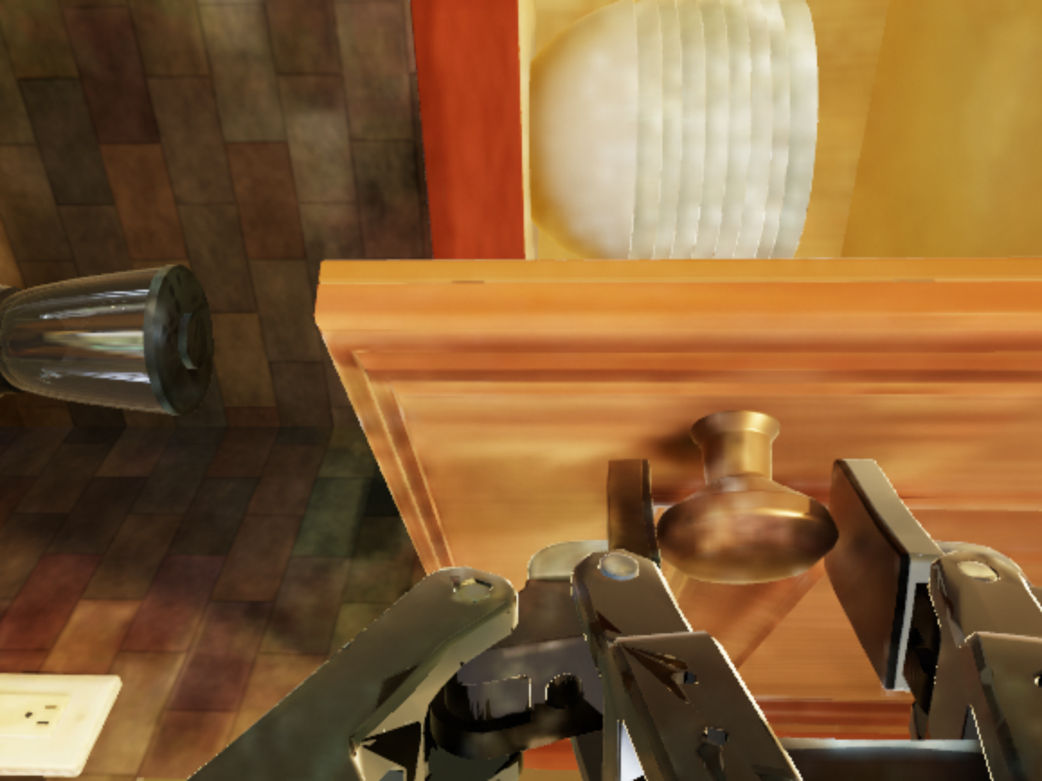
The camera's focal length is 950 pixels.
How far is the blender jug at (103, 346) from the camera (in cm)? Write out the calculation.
Real span: about 8.9 cm
Opposite edges: (103, 275), (103, 404)
Span in pixels = 404 - 275 = 129 px
Depth = focal length * real span / span in pixels = 950 * 8.9 / 129 = 65.5 cm
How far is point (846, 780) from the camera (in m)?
0.090
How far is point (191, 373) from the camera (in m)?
0.687
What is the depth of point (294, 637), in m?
0.691
